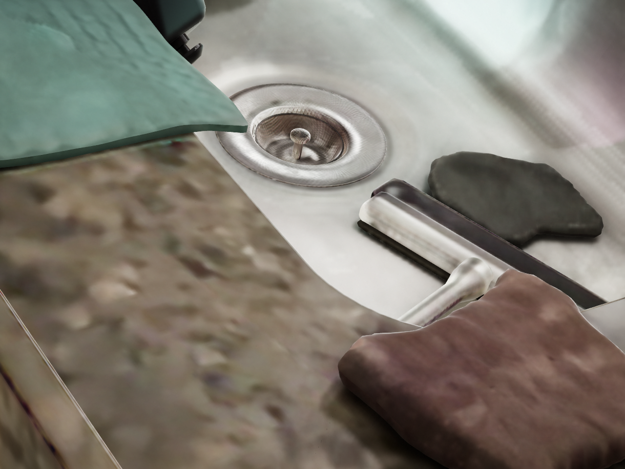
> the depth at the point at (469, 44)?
Approx. 0.983 meters
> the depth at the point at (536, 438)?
Approx. 0.544 meters
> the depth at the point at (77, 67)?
Approx. 0.691 meters
